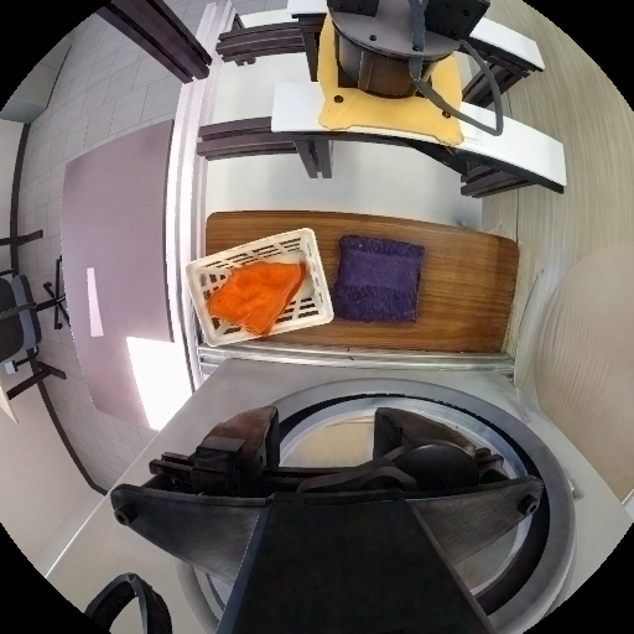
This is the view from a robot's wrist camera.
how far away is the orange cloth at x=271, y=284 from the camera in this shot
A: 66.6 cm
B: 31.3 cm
B
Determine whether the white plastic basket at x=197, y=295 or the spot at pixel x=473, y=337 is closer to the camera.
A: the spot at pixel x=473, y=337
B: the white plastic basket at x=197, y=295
B
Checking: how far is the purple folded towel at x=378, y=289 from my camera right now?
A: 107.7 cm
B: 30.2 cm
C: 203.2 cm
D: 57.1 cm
B
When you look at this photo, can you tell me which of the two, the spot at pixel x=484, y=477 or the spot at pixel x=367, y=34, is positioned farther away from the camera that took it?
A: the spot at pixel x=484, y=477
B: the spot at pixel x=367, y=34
B
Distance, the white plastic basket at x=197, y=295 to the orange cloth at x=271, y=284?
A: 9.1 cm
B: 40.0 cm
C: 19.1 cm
A
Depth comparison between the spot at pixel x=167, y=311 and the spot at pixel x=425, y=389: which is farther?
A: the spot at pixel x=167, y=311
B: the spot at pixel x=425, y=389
A
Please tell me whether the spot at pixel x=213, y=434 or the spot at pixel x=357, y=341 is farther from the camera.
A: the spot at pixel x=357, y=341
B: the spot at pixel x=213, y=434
A
